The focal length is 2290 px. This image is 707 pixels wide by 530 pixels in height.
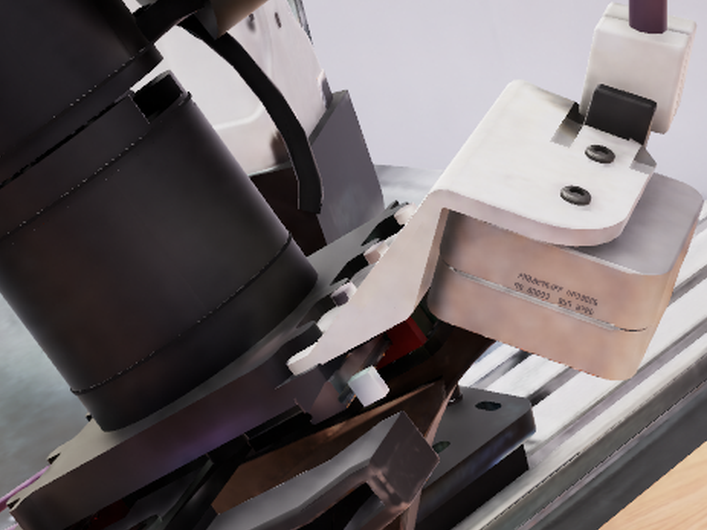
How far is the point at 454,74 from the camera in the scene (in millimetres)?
1112

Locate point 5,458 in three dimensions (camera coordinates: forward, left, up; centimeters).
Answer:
(94.6, 14.5, -8.1)

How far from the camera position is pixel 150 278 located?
1.497 ft

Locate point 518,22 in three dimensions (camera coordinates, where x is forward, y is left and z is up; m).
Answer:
(1.069, -0.076, 0.112)

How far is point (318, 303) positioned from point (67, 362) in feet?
0.177

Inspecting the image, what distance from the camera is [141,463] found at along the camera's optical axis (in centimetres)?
46.0

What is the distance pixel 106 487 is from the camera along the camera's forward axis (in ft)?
1.529

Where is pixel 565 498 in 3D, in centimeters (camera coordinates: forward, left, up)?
(85.3, -7.9, -8.7)

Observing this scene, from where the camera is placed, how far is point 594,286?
0.416 m

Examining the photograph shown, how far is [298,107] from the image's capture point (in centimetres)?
72.3

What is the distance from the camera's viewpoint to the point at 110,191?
453 millimetres

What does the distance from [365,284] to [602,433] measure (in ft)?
1.439

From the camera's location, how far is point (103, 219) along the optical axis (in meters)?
0.454

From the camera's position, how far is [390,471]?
0.429 m
